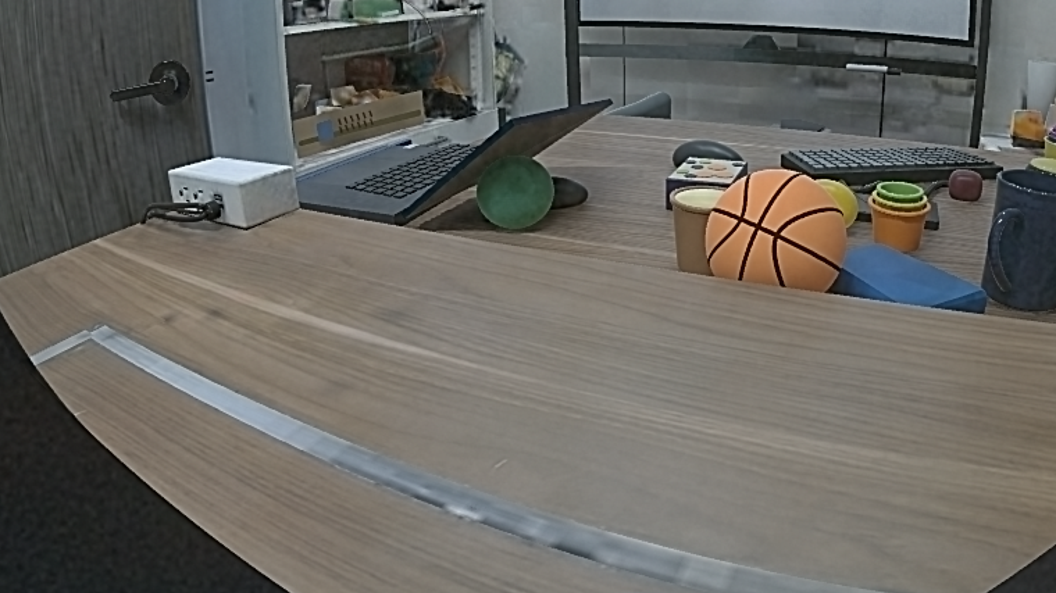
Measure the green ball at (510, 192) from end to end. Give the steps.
Real size ≈ 8.0 cm
Endpoints: (476, 192), (554, 192)
Size in the image = 554 − 476 = 78 px
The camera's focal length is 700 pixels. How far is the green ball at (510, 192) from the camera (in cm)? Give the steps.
Depth = focal length × real size / size in the image = 700 × 8.0 / 78 = 71.8 cm
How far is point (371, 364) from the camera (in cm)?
37.7
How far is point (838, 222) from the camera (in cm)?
50.1
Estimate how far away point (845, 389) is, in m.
0.352
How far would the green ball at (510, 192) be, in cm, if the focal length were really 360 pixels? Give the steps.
Depth = focal length × real size / size in the image = 360 × 8.0 / 78 = 36.9 cm
